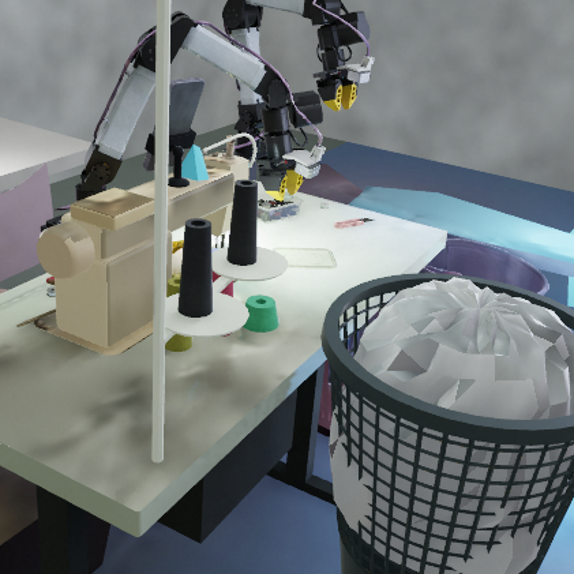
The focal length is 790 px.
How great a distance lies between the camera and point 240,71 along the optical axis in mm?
1583

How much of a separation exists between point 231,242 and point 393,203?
1905mm

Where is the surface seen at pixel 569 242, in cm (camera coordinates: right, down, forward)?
(99.0, -15.8, 274.2)

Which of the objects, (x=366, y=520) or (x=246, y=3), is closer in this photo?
(x=366, y=520)

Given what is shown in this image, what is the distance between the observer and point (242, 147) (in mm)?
2125

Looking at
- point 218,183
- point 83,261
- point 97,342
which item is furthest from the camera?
point 218,183

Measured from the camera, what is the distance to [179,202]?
1.285 m

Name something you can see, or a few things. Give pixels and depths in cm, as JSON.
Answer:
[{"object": "black thread cone", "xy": [194, 248], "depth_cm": 92.2}, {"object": "laundry basket", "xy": [438, 462], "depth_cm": 99.2}, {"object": "green thread cone", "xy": [269, 322], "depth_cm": 130.3}, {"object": "thread stand", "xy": [168, 325], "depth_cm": 93.8}]

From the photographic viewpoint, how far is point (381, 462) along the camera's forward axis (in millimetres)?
1053

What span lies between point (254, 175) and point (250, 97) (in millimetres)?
228

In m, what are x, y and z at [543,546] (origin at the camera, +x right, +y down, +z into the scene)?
(0.360, 0.363, 1.122)

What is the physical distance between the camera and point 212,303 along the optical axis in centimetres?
96.8

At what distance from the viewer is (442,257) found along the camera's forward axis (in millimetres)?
2638

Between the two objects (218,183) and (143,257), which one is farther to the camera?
(218,183)

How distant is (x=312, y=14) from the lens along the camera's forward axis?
6.084 feet

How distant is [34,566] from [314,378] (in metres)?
0.738

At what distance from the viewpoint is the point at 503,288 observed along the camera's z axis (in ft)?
4.199

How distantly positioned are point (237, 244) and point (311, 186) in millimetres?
2239
